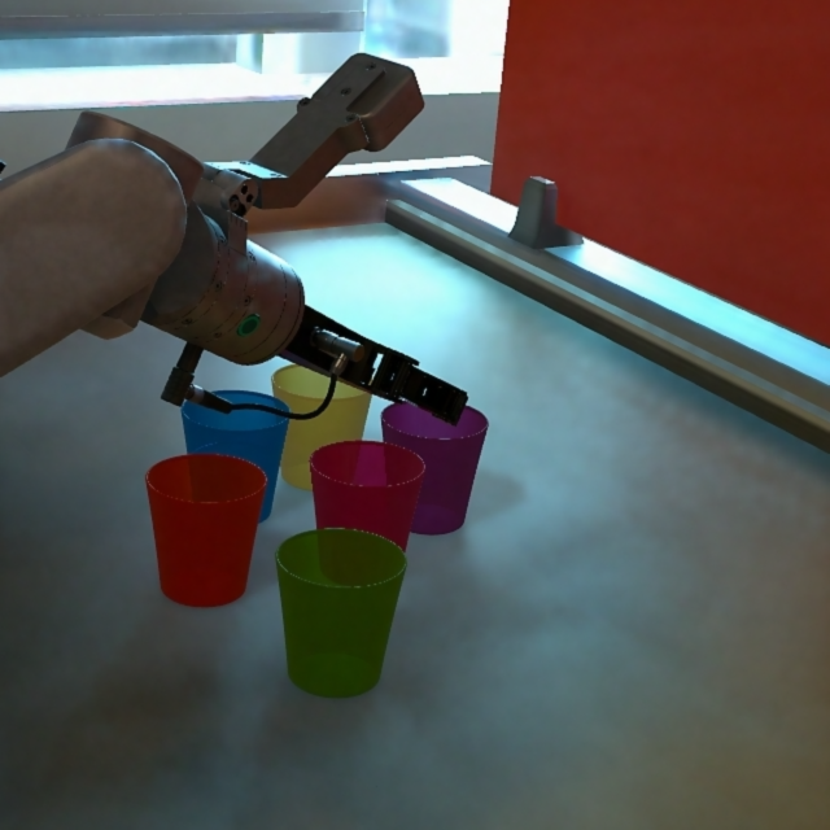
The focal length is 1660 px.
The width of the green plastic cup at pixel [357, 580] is 6.5 centimetres.
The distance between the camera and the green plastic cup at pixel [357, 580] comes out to 102.3 centimetres.
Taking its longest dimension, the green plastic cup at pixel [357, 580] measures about 10.4 centimetres.
